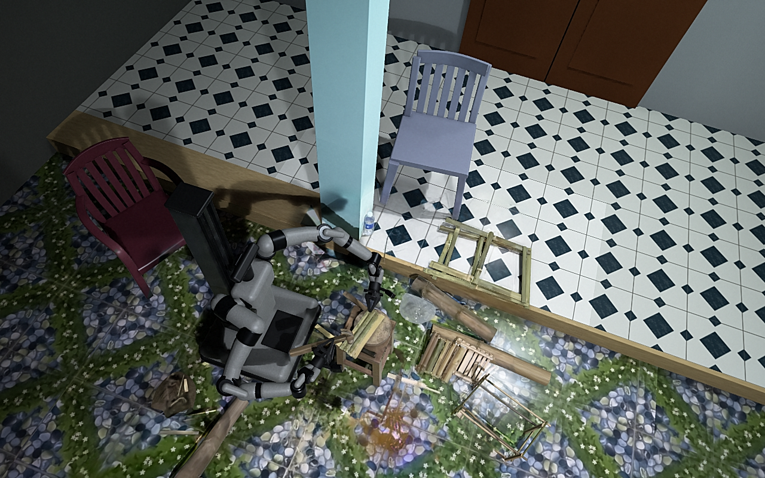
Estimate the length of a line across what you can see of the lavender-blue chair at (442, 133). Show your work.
Real size ≈ 43.5 cm
Edge pixels: (399, 123), (473, 140)
Apparent size = √((473 − 399)² + (140 − 123)²) = 76 px
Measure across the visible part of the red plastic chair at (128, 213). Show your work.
Real size ≈ 50.5 cm
Edge pixels: (98, 240), (175, 173)
Apparent size = √((175 − 98)² + (240 − 173)²) = 102 px
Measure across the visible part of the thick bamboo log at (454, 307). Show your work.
Real size ≈ 53.9 cm
Edge pixels: (414, 280), (494, 335)
Apparent size = √((494 − 414)² + (335 − 280)²) = 97 px
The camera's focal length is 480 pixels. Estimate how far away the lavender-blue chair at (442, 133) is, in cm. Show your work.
Distance = focal length × real size ÷ apparent size = 480 × 43.5 ÷ 76 = 274.7 cm
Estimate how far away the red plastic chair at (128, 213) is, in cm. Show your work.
Distance = focal length × real size ÷ apparent size = 480 × 50.5 ÷ 102 = 237.6 cm
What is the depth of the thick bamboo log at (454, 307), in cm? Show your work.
Distance = focal length × real size ÷ apparent size = 480 × 53.9 ÷ 97 = 266.7 cm
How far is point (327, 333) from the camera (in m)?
2.250
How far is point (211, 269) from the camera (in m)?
1.943
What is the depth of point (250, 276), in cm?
197.0
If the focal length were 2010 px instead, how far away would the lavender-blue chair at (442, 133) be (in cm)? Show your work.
Distance = focal length × real size ÷ apparent size = 2010 × 43.5 ÷ 76 = 1150.5 cm
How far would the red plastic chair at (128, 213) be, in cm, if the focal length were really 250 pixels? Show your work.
Distance = focal length × real size ÷ apparent size = 250 × 50.5 ÷ 102 = 123.8 cm
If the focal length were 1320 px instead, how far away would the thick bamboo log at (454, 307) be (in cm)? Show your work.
Distance = focal length × real size ÷ apparent size = 1320 × 53.9 ÷ 97 = 733.5 cm
